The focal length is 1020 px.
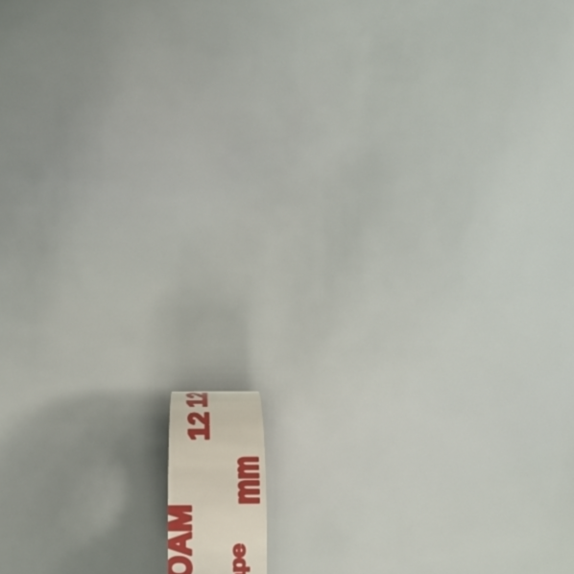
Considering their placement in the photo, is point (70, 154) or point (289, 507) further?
point (289, 507)

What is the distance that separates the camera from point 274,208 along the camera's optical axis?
192 mm

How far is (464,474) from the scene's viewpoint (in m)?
0.209

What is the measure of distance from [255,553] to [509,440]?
0.071m

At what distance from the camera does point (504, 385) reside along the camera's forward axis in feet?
0.672

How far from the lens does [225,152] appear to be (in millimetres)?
189

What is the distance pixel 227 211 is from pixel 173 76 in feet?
0.087

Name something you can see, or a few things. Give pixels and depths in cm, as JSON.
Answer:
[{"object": "white tape roll", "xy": [212, 509], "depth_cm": 15.8}]

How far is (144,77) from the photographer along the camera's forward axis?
0.605ft

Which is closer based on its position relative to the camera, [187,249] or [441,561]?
[187,249]

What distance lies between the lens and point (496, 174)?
0.194 metres

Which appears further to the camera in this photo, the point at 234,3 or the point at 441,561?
the point at 441,561

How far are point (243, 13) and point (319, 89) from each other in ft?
0.063

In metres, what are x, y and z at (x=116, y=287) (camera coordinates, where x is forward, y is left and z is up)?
(0.194, 0.033, 0.000)

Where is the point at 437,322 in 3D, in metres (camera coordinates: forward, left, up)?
(0.200, -0.029, -0.007)

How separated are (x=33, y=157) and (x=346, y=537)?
0.326 feet

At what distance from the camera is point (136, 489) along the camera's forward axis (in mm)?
204

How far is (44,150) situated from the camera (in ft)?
0.610
